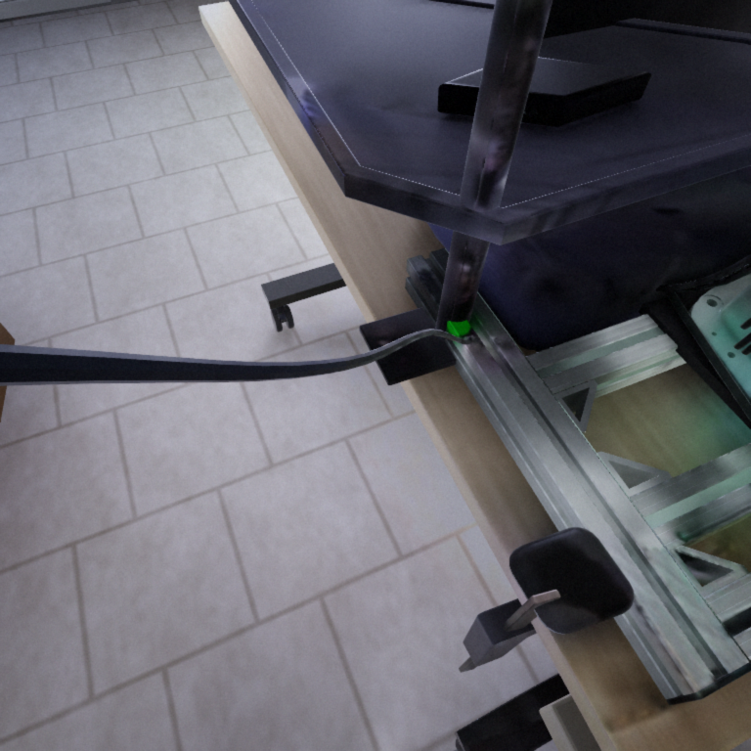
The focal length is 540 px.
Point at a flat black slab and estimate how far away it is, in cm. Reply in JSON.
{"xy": [577, 98], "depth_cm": 41.8}
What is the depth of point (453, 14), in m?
0.570
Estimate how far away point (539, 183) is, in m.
0.395
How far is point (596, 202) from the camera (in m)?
0.388
